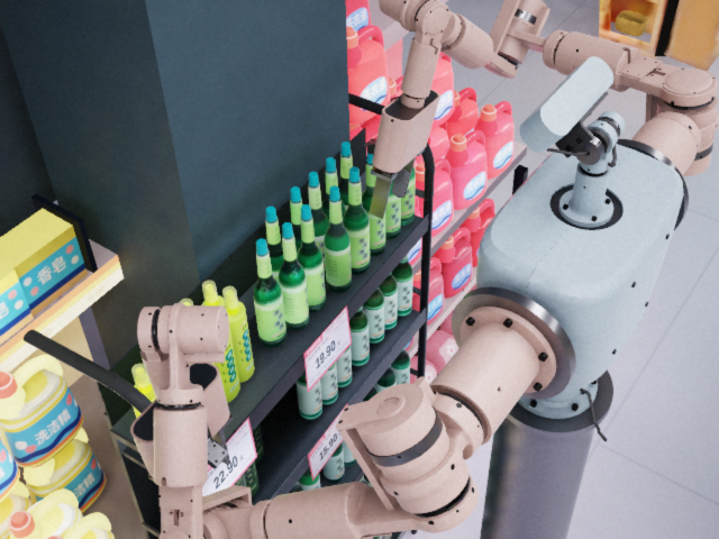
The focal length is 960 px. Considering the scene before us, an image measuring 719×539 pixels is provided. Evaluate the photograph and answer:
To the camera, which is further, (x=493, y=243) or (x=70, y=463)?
(x=70, y=463)

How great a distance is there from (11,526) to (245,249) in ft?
2.052

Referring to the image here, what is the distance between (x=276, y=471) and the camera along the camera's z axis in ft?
6.219

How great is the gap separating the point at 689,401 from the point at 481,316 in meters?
2.287

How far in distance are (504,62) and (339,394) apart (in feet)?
2.569

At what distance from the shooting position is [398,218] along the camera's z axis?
1.909m

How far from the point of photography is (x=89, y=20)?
1369 millimetres

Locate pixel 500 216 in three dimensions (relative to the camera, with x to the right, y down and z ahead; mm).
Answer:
(178, -67, 1208)

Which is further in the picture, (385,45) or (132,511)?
(385,45)

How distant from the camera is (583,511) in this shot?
292.0cm

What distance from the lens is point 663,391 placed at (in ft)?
10.623

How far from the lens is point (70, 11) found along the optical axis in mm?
1384

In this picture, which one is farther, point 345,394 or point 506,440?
point 345,394

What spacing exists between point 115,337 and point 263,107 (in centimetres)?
68.7

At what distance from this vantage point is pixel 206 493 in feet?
5.131

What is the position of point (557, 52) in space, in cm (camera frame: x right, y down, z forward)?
(32.9, -36.1, 158.8)

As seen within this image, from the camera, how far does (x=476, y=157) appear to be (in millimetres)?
2444
